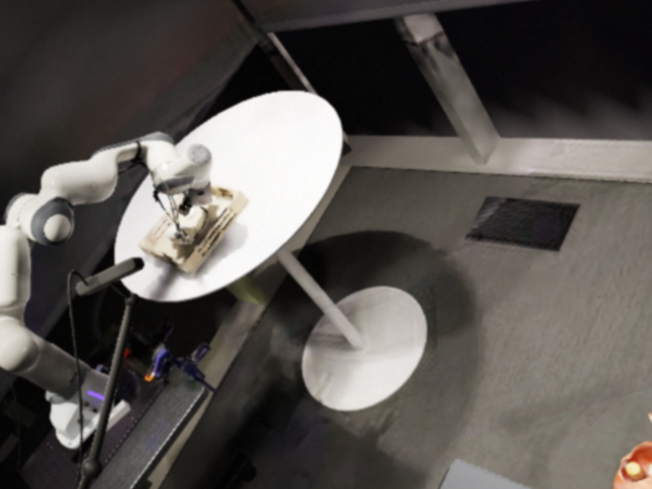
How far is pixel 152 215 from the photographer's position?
8.570 ft

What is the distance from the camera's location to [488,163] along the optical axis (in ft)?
11.272

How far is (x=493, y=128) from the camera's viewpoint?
11.296 feet

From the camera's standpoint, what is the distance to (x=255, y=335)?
3569 mm

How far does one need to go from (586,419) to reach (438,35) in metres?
1.601

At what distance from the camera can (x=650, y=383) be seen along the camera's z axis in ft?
8.013

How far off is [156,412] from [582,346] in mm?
1506

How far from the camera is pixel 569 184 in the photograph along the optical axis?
312.6cm

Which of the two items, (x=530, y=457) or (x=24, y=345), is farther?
(x=530, y=457)

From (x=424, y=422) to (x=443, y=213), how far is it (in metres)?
1.027

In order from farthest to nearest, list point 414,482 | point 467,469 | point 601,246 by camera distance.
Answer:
point 601,246, point 414,482, point 467,469

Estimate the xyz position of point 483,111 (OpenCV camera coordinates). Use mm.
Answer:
(708, -599, 3366)

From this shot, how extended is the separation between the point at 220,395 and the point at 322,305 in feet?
2.743

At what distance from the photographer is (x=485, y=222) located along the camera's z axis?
127.51 inches

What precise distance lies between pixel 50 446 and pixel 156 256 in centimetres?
65.2

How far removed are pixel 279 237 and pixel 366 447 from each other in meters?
1.088

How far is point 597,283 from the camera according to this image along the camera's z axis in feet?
9.090

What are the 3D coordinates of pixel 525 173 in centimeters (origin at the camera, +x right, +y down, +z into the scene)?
(87.4, -31.1, 327.7)

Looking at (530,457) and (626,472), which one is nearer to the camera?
(626,472)

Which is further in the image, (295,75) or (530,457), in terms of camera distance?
(295,75)

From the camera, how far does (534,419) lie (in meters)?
2.574

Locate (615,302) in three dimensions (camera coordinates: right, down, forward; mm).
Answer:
(1036, 209, 2684)

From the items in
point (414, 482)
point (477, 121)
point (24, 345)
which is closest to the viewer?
point (24, 345)
